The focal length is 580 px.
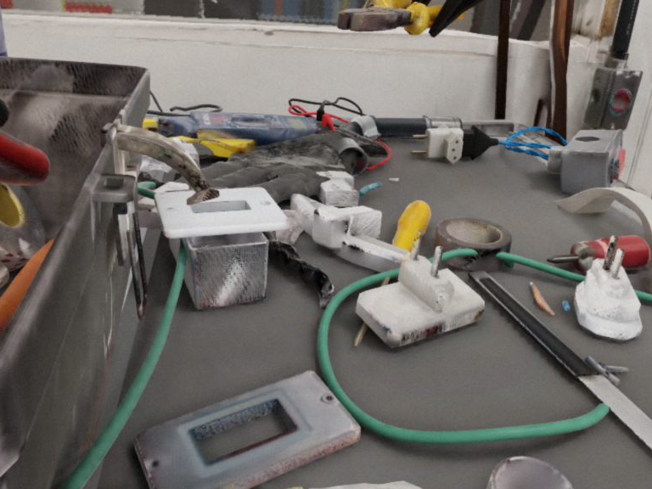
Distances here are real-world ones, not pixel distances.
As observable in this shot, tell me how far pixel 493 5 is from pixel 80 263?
0.888 meters

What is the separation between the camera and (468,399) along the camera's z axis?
0.289 m

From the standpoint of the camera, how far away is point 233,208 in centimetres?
38.3

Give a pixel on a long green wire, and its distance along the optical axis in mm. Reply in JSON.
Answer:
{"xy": [76, 474], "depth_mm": 170}

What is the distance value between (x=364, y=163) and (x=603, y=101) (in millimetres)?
512

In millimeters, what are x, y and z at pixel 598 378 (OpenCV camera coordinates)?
(146, 71, 303)

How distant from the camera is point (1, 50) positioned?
42.0cm

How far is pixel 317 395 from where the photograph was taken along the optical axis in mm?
275

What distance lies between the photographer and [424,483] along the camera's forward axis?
239mm

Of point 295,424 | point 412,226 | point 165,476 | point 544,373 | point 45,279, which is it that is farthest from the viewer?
point 412,226

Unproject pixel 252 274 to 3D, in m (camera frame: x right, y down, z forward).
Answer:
(-0.044, 0.018, 0.351)

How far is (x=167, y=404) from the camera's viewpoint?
27.5 centimetres

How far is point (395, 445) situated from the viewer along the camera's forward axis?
0.258 m

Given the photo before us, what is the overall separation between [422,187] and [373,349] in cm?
29.1

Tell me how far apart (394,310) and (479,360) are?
55mm

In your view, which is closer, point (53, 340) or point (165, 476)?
point (53, 340)

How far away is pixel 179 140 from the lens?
1.912ft

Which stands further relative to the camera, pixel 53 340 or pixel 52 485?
pixel 52 485
